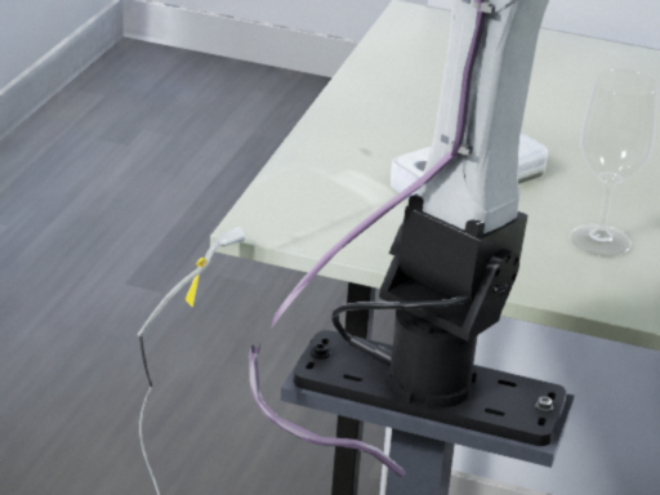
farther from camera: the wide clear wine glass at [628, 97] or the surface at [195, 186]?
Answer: The surface at [195, 186].
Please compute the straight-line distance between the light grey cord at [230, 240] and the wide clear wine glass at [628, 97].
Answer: 1.2 ft.
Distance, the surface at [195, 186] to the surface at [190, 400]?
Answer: 2.2 ft.
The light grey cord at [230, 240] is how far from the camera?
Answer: 4.7 ft.
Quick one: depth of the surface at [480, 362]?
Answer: 7.1 ft.
